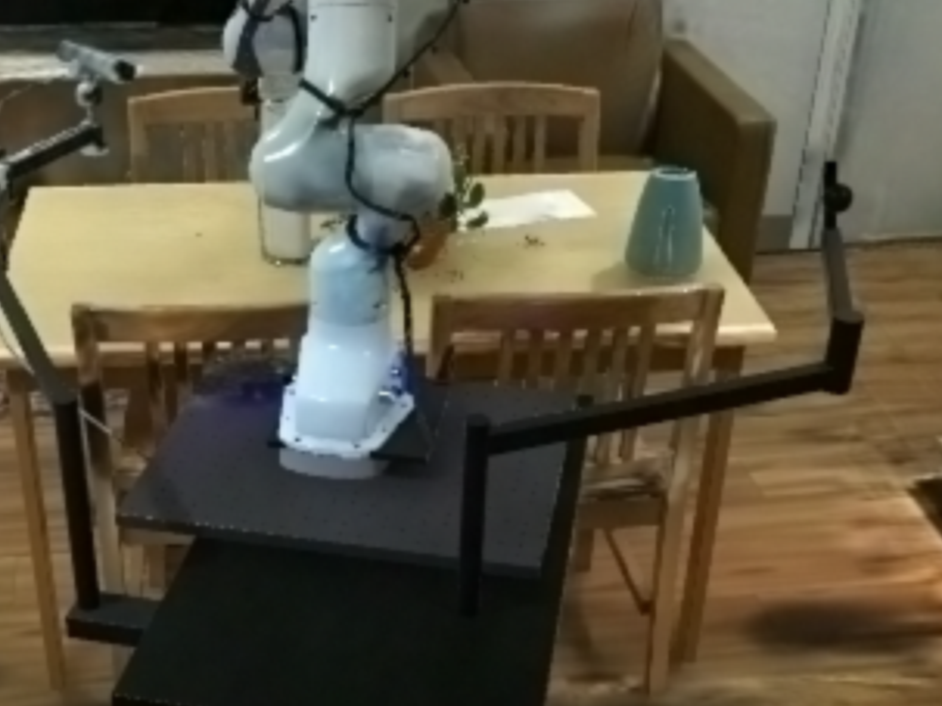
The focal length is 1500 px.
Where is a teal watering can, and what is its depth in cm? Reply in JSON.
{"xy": [654, 253], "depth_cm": 261.8}
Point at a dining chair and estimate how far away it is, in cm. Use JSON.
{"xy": [452, 107], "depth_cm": 324.0}
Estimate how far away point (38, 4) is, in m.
3.836
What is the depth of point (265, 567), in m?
1.857
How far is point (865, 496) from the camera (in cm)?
342.1
